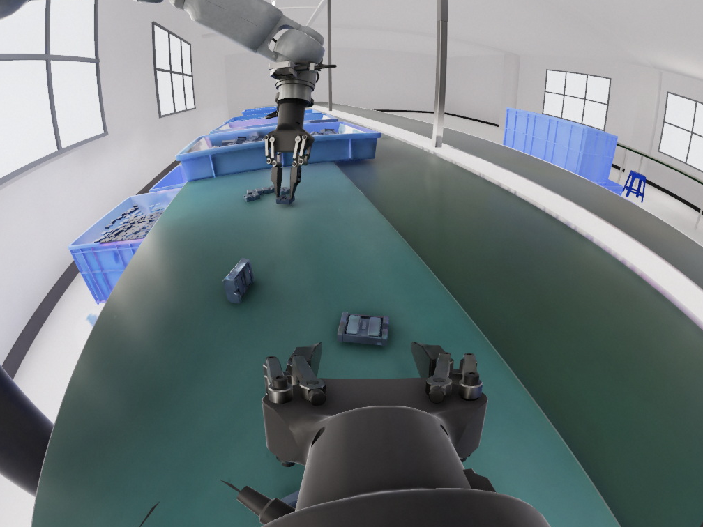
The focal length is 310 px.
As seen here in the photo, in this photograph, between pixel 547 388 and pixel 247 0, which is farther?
pixel 247 0

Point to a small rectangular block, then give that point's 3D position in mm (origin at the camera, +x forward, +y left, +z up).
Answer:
(367, 325), at (276, -15, -57)

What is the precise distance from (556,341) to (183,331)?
15.51 inches

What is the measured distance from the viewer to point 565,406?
0.670 feet

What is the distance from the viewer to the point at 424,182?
28.11 inches

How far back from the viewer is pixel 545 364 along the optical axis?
0.25 metres

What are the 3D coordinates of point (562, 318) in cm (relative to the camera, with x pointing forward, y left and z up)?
(30.0, -25.2, -6.5)

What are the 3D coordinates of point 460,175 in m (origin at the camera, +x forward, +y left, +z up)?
(0.791, -0.305, 0.246)

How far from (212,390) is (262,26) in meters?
0.56

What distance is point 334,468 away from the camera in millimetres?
60

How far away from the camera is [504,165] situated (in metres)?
0.90

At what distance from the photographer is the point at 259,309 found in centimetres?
30.9

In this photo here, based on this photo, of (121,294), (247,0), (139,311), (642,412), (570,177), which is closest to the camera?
(642,412)

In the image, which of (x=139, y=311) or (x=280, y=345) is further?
(x=139, y=311)

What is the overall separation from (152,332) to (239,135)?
967 mm

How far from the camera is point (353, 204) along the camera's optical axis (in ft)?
1.82

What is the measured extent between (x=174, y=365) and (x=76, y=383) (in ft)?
0.39

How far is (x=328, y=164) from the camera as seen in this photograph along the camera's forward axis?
824 millimetres
